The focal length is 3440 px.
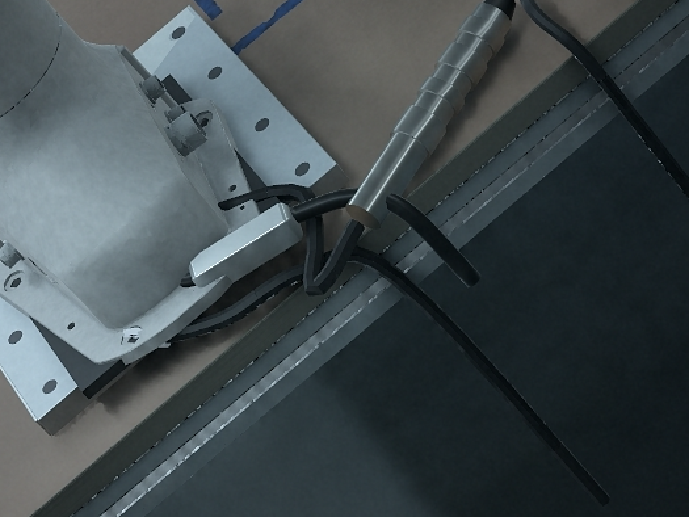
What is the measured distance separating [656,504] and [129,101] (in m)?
0.93

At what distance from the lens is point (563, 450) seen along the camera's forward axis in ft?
7.43

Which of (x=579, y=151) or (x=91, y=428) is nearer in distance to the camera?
(x=91, y=428)

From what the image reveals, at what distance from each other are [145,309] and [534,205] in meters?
1.16

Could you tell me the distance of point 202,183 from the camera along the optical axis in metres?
2.17

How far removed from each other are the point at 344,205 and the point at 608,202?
43.59 inches

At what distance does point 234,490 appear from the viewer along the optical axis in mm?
3217

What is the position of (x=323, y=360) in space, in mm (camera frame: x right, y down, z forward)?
(-13, 64, 2166)

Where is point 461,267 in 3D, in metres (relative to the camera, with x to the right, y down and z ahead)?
(0.072, 0.005, 2.127)

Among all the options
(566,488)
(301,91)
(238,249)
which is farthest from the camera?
(566,488)

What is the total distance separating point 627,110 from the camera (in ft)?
7.04

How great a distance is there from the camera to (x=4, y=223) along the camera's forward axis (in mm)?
2151

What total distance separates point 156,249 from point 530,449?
98.5cm

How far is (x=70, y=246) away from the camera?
2118 millimetres

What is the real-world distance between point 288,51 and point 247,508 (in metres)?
0.98

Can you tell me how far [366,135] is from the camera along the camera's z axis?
7.175ft

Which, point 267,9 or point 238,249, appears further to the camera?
point 267,9

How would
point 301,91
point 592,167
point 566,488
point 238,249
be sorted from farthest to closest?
point 592,167, point 566,488, point 301,91, point 238,249

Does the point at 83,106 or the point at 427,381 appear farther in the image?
the point at 427,381

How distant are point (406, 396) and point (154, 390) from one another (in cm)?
105.0

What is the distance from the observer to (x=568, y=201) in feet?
10.58

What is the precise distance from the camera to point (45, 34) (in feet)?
6.96

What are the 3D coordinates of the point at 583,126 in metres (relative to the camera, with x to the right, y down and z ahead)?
(0.150, -0.083, 2.163)
